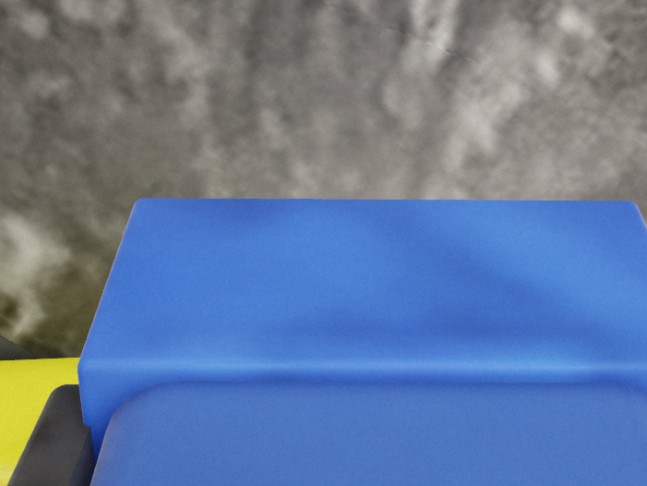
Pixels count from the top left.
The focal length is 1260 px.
The point at 521,164 lies at roughly 0.224 meters from the camera.
The blue block at 465,464 lies at roughly 0.112 meters from the camera.
The point at 110,67 lies at roughly 0.217 meters from the camera.
